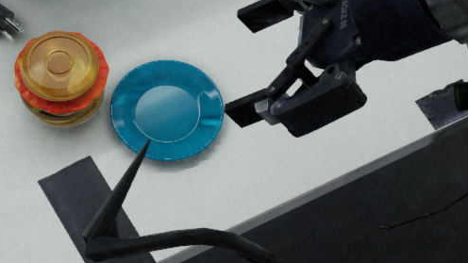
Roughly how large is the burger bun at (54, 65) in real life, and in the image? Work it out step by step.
True size ≈ 6.5 cm
Edges: (19, 65), (98, 65)
Size in pixels = 98 − 19 = 79 px
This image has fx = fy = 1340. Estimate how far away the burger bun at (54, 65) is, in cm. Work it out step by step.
Distance = focal length × true size / size in pixels = 1340 × 6.5 / 79 = 110.3 cm
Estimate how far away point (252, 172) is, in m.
1.134
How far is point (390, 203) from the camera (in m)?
1.971
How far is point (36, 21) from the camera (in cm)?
119.9
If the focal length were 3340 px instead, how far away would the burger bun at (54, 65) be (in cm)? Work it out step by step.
Distance = focal length × true size / size in pixels = 3340 × 6.5 / 79 = 274.8 cm
